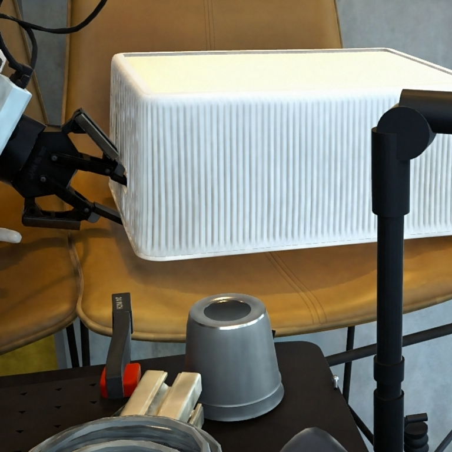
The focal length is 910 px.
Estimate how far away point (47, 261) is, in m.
0.930
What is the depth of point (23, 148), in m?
0.919
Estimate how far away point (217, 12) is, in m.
1.215
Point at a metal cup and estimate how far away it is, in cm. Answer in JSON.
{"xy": [238, 321], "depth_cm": 64.8}
